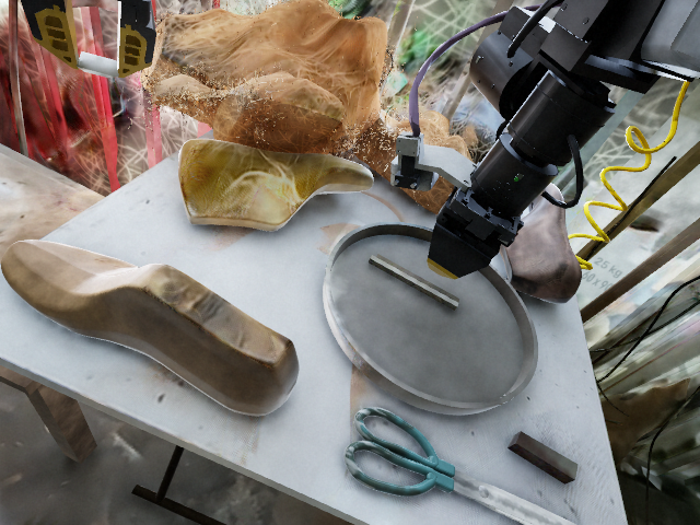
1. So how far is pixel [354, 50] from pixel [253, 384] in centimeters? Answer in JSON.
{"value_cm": 39.6}
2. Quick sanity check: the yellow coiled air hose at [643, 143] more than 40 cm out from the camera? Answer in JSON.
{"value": true}
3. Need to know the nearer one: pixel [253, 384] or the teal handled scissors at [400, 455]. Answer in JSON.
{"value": "pixel [253, 384]"}
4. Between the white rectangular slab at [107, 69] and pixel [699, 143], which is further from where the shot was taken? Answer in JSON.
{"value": "pixel [699, 143]"}
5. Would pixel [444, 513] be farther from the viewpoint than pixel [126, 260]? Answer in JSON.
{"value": false}
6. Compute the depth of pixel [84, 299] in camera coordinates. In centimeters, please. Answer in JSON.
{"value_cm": 27.4}
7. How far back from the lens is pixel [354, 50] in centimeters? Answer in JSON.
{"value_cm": 45.0}
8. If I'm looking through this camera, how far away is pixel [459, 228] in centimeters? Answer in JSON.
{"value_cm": 34.5}
